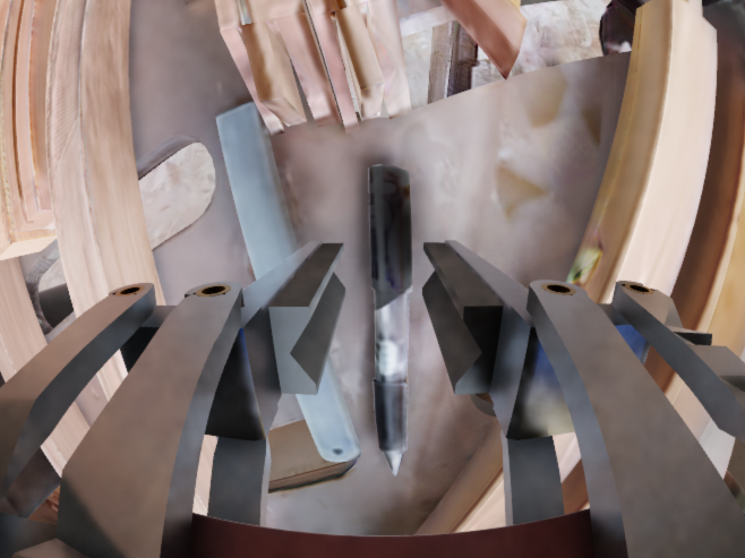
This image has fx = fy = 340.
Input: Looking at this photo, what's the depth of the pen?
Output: 11.9 cm
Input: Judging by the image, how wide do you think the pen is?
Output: 1.3 cm
